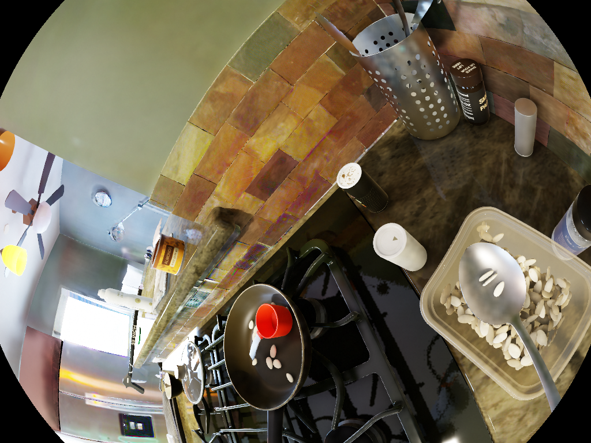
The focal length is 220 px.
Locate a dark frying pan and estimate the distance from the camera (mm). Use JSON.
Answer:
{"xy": [291, 348], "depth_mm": 286}

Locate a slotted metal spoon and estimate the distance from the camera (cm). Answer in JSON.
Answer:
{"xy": [490, 311], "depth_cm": 14.9}

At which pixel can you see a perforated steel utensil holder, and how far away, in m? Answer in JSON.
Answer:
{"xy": [422, 115], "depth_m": 0.254}

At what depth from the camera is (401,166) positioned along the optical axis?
329 mm

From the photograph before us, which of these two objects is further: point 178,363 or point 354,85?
point 178,363

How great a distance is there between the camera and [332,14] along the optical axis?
212 millimetres

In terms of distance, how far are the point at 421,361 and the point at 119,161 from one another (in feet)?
1.74

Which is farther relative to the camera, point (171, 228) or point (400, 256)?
point (171, 228)

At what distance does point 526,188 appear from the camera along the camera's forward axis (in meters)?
0.17

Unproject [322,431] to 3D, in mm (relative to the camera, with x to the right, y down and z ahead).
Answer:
(45, 343, 242)

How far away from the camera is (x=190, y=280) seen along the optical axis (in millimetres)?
434

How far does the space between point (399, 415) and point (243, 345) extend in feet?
0.95

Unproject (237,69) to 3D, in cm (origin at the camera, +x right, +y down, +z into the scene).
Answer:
(-7.9, -20.8, 24.5)

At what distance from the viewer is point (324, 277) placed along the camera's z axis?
1.206 feet

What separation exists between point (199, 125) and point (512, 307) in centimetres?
44.9

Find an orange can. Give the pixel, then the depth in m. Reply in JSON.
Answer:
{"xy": [169, 254], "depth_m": 0.417}

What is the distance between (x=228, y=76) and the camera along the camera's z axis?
0.815 ft

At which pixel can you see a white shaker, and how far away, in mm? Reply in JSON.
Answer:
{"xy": [389, 235], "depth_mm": 216}

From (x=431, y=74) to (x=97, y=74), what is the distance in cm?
45.4

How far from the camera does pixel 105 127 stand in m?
0.23

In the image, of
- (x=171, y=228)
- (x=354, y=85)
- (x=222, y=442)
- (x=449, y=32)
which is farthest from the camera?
(x=171, y=228)

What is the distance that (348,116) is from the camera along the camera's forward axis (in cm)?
34.0

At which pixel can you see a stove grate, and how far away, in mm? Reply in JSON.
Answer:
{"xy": [407, 420], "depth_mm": 156}
